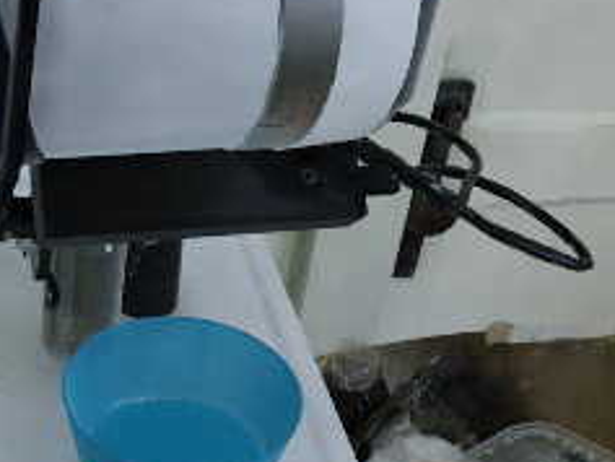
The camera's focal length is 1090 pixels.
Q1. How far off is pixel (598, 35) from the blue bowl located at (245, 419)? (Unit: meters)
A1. 0.699

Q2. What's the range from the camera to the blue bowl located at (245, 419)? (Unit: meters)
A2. 0.599

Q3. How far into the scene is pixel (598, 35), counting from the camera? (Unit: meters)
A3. 1.132

